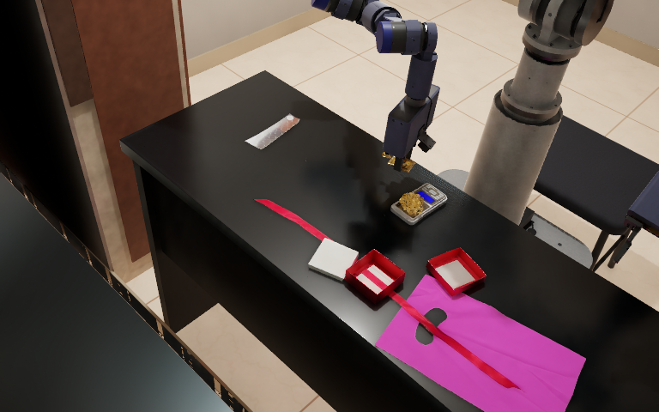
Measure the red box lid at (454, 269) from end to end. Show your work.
Actual span ≈ 8.4 cm
Edge pixels: (441, 254), (470, 287)
Span in the image = √((470 - 441)² + (287 - 254)²) = 44 px
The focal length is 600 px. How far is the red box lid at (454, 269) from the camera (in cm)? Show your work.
Depth = focal length × actual span / span in the image = 600 × 8.4 / 44 = 114.5 cm
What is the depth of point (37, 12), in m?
1.288
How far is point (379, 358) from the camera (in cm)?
101.4
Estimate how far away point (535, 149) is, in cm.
141.4
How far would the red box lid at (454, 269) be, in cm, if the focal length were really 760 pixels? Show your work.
Depth = focal length × actual span / span in the image = 760 × 8.4 / 44 = 145.1 cm
